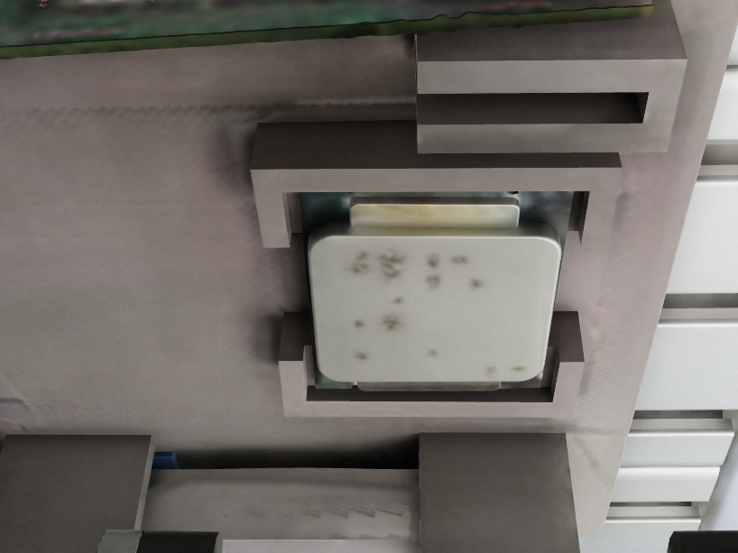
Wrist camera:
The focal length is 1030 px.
Input: Quick check: how far is the point at (x=335, y=411) from the point at (x=183, y=204)? [centimeters] Don't use digits.
Output: five centimetres
Input: What's the camera's distance to the point at (x=186, y=314)? [centimeters] Don't use digits.
Output: twenty-one centimetres
Input: Camera-to-point at (x=569, y=262) range? [centimeters] Don't use digits.
Output: twenty centimetres
Input: Which is nearer in depth, the point at (x=298, y=148) or the point at (x=335, y=411)?
Output: the point at (x=298, y=148)
Input: Depth to the point at (x=559, y=140), please. [centimeters] Don't use digits.
Output: fourteen centimetres
Input: How far is the point at (x=186, y=314) to the point at (x=678, y=69)? [centimeters] Don't use digits.
Output: eleven centimetres
